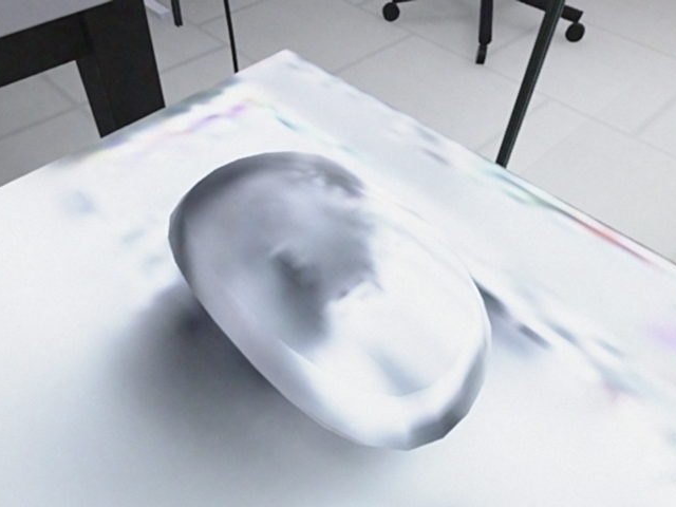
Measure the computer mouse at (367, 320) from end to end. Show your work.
Actual span ~ 11.3 cm
Edges: (215, 168), (464, 417)
Apparent span = sqrt((464 - 215)**2 + (417 - 168)**2) = 352 px
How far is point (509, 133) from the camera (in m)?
1.079
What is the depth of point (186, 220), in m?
0.181
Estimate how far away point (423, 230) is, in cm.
17.6
